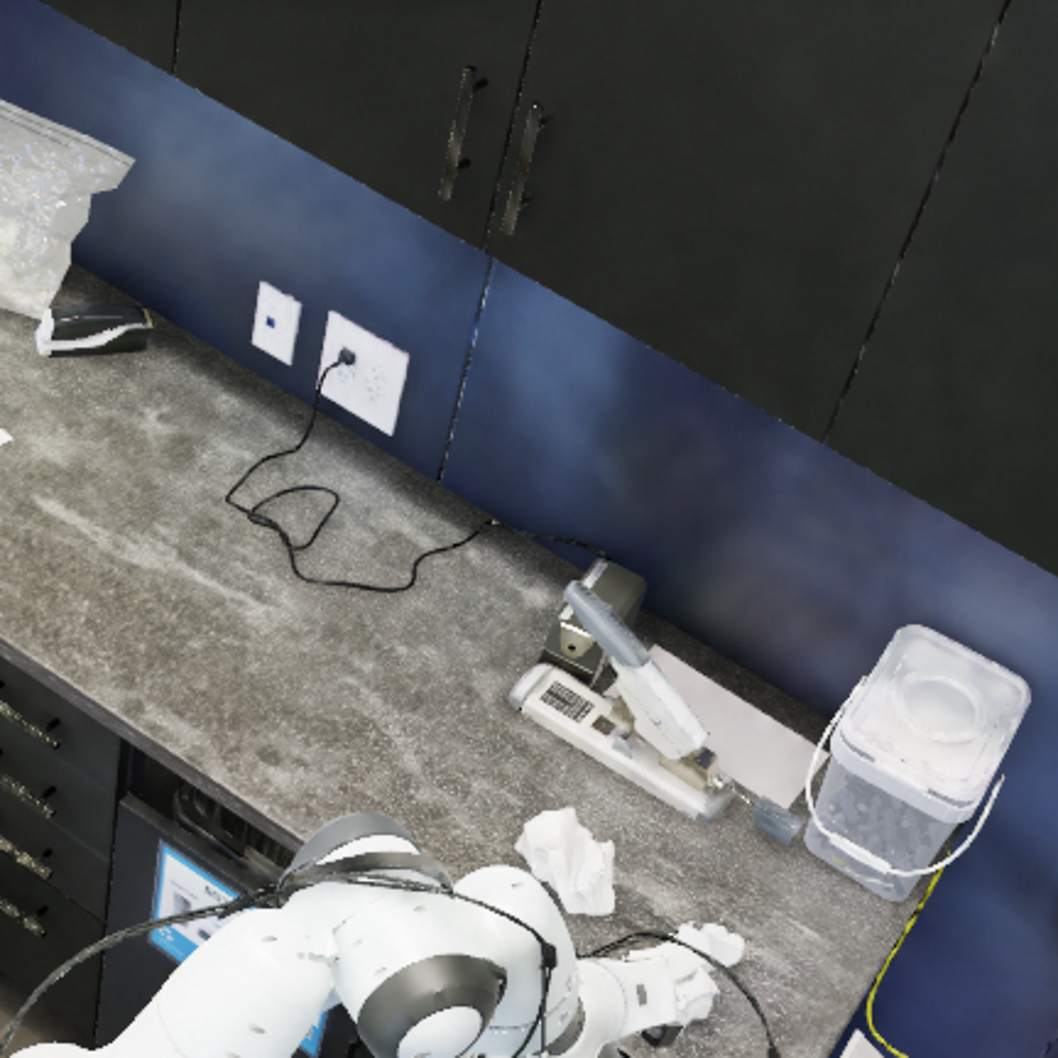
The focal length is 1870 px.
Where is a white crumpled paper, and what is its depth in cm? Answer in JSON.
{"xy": [586, 858], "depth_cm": 221.5}
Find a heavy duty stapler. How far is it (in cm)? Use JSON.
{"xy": [691, 784], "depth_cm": 238.5}
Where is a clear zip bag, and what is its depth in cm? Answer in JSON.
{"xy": [15, 251], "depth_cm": 270.2}
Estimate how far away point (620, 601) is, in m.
2.490
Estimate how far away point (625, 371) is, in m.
2.430
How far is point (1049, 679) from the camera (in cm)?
233.9
